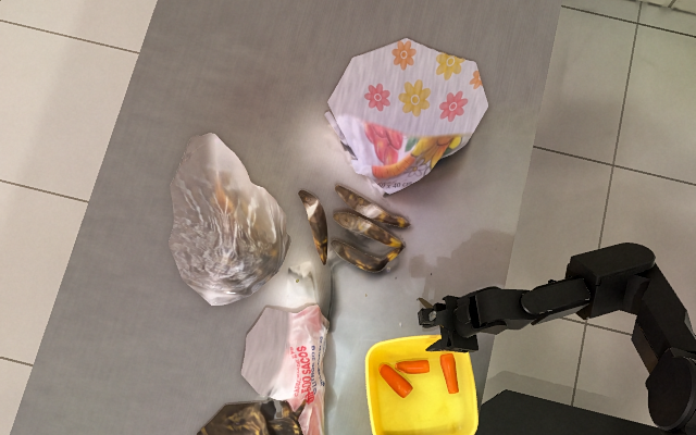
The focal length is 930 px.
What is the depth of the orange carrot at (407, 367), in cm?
188.7
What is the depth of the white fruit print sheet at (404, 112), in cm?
208.8
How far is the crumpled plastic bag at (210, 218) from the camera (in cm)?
194.0
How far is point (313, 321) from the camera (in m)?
1.877
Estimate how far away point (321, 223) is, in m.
1.935
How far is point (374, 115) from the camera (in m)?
2.014
